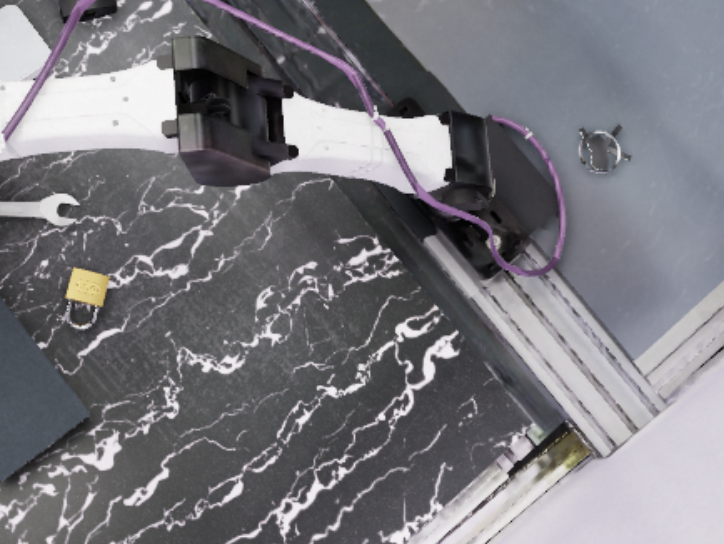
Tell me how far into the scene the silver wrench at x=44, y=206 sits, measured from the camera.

Approx. 4.2 feet.

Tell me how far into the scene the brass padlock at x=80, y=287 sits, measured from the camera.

Approx. 4.1 feet.

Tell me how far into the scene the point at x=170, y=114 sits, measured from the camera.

Approx. 3.2 feet.

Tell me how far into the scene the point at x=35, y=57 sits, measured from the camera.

Approx. 4.2 feet.

